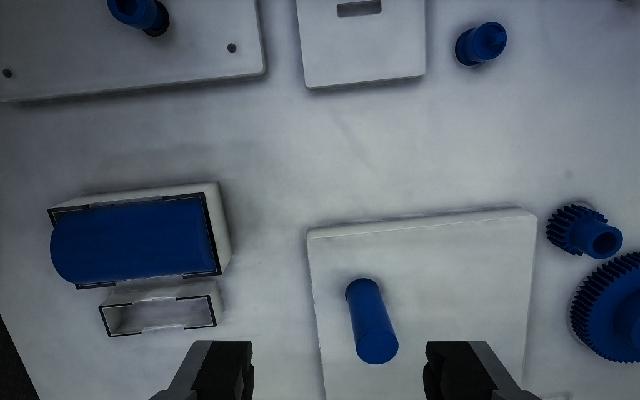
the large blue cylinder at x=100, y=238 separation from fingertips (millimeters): 101
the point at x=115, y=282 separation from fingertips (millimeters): 110
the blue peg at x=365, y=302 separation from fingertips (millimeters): 46
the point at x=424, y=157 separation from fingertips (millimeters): 97
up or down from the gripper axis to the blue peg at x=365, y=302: down
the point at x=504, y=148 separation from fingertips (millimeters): 120
